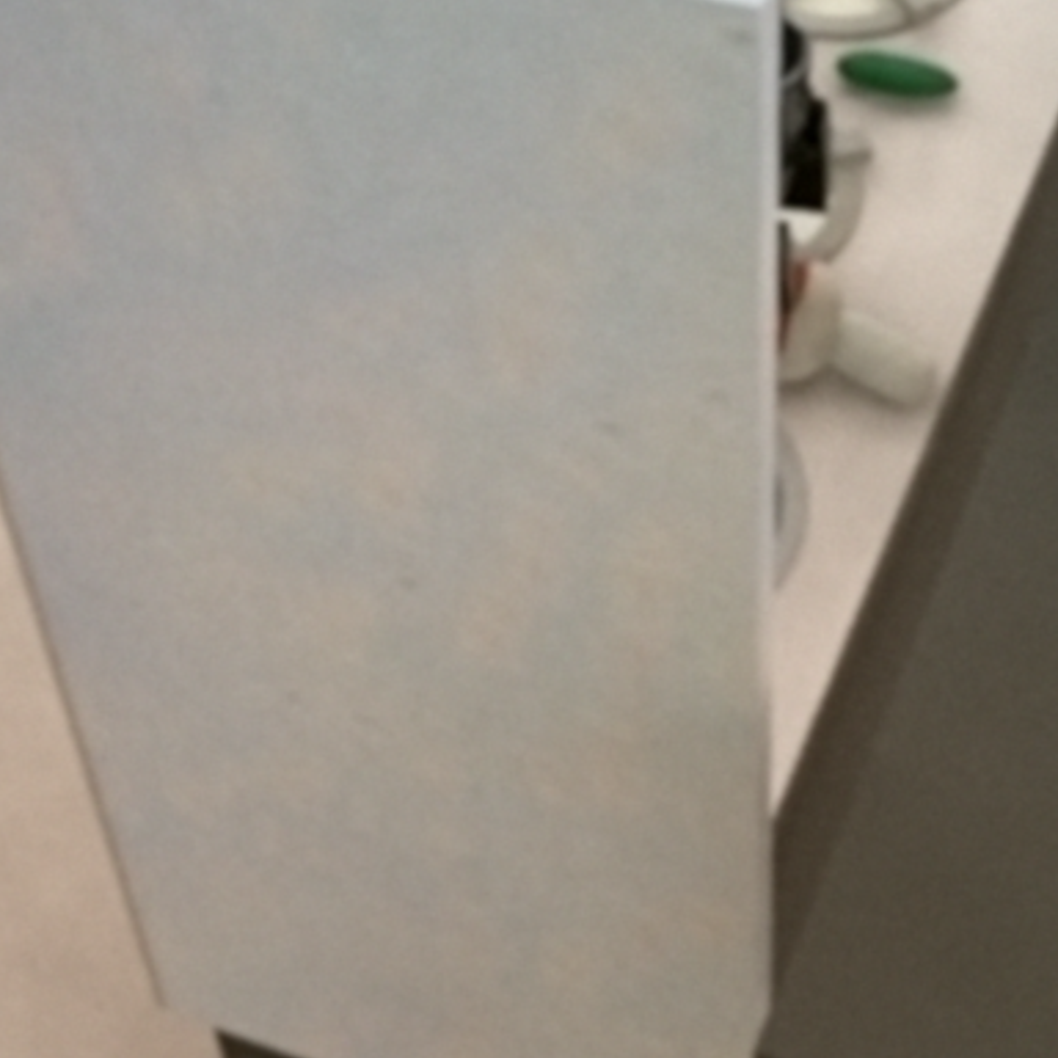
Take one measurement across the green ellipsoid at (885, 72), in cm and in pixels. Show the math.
Physical size: about 5.6 cm
Edges: (835, 64), (958, 85)
Apparent size = sqrt((958 - 835)^2 + (85 - 64)^2) = 125 px
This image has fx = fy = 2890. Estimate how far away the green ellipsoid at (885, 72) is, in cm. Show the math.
Distance from the camera = focal length * physical size / apparent size = 2890 * 5.6 / 125 = 129.5 cm
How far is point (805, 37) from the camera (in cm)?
110.3
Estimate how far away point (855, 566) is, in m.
1.15
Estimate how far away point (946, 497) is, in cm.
132.4
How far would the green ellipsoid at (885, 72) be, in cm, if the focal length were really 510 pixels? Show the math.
Distance from the camera = focal length * physical size / apparent size = 510 * 5.6 / 125 = 22.8 cm
